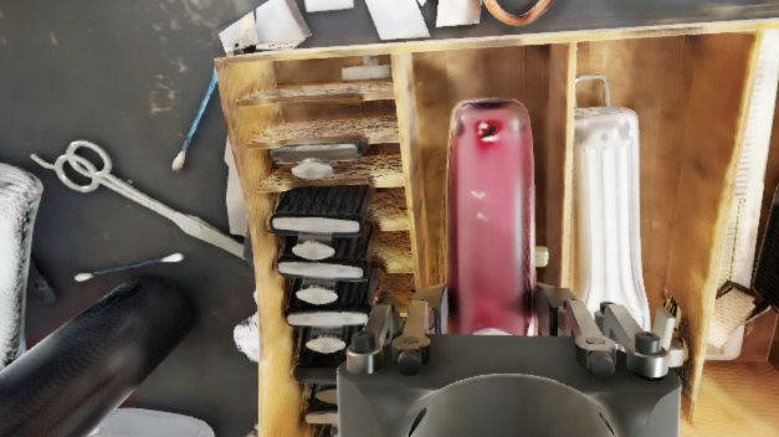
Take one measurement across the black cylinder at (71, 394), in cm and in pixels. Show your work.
Actual span ≈ 5.6 cm
Edge pixels: (28, 350), (100, 424)
Apparent span = √((100 - 28)² + (424 - 350)²) = 103 px
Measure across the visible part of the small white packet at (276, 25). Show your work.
Actual span ≈ 2.9 cm
Edge pixels: (257, 35), (301, 12)
Apparent span = √((301 - 257)² + (35 - 12)²) = 50 px
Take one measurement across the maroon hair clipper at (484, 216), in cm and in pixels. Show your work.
Actual span ≈ 4.0 cm
Edge pixels: (446, 216), (533, 216)
Apparent span = 533 - 446 = 87 px
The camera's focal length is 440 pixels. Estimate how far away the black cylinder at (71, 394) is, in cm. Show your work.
Distance from the camera = focal length · actual span / apparent span = 440 · 5.6 / 103 = 23.9 cm
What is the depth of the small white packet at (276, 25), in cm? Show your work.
Distance from the camera = focal length · actual span / apparent span = 440 · 2.9 / 50 = 25.5 cm
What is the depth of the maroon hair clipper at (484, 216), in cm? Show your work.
Distance from the camera = focal length · actual span / apparent span = 440 · 4.0 / 87 = 20.2 cm
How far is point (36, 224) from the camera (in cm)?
30.4
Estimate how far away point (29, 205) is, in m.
0.27
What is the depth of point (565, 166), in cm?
21.4
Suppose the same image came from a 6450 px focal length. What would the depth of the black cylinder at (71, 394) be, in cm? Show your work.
Distance from the camera = focal length · actual span / apparent span = 6450 · 5.6 / 103 = 350.7 cm
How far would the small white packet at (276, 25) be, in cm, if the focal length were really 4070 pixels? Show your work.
Distance from the camera = focal length · actual span / apparent span = 4070 · 2.9 / 50 = 236.1 cm
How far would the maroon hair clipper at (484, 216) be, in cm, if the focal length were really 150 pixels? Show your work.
Distance from the camera = focal length · actual span / apparent span = 150 · 4.0 / 87 = 6.9 cm
